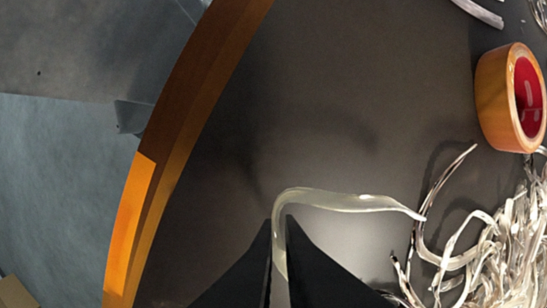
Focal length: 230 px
Centering the tool tip on the orange tape roll at pixel (507, 124) calls for a sideways translation of 18.8 cm to the right.
The approach-axis offset between the TCP and the orange tape roll at pixel (507, 124) is 2.0 cm.
To aim directly at the orange tape roll at pixel (507, 124), the end effector must shift, in its own camera frame, up.
